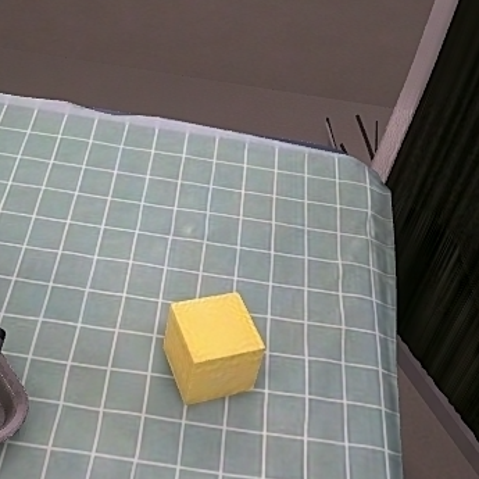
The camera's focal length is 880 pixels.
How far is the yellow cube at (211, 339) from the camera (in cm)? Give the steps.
Real size ~ 9.6 cm
Endpoints: (202, 297), (225, 395)
Apparent size = sqrt((225 - 202)**2 + (395 - 297)**2) = 101 px
Distance = focal length * real size / apparent size = 880 * 9.6 / 101 = 83.6 cm
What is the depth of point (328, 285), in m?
0.977
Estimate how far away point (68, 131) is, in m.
1.102
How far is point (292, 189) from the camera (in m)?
1.085
